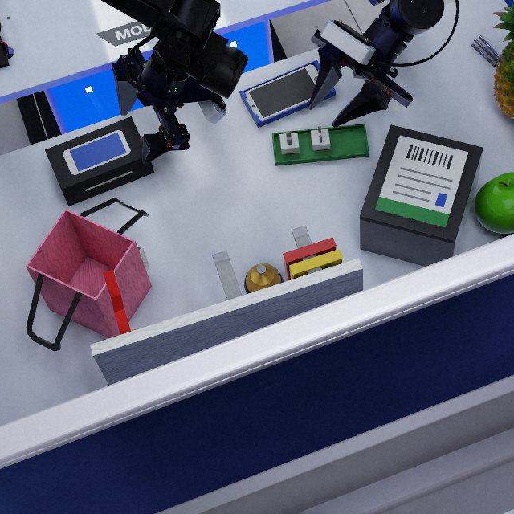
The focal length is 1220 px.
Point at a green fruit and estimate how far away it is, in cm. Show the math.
Location: (502, 200)
Edge pixels: (492, 231), (512, 171)
Span in the image = sqrt((512 - 492)**2 + (231 - 171)**2) = 63 px
Actual span ~ 8.5 cm
Distance = focal length * actual span / span in the image = 1220 * 8.5 / 63 = 164.6 cm
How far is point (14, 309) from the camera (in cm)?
165.4
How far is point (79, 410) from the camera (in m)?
1.095
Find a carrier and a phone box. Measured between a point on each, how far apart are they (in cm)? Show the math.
Carrier: pixel (77, 260), depth ~ 166.2 cm
Phone box: pixel (83, 181), depth ~ 168.8 cm
Offset across the image ~ 11.0 cm
Depth offset = 168.8 - 166.2 = 2.6 cm
Straight-line distance = sqrt(offset across the image**2 + depth offset**2) = sqrt(11.0**2 + 2.6**2) = 11.3 cm
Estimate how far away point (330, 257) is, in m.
1.453
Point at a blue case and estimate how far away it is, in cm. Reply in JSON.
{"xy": [299, 108], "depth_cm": 178.4}
